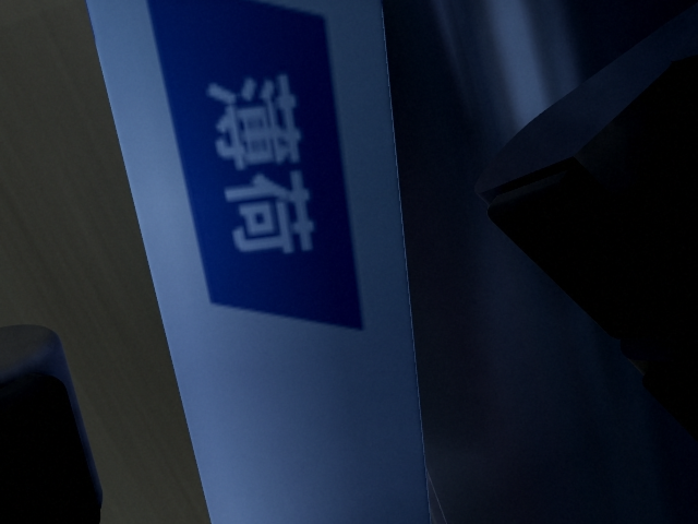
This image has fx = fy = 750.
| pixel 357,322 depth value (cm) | 8.9 |
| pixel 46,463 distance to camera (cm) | 8.1 |
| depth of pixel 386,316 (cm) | 8.9 |
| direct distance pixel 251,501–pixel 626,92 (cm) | 6.8 |
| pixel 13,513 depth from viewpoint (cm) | 7.8 |
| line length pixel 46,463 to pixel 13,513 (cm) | 0.6 |
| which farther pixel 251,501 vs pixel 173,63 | pixel 251,501 |
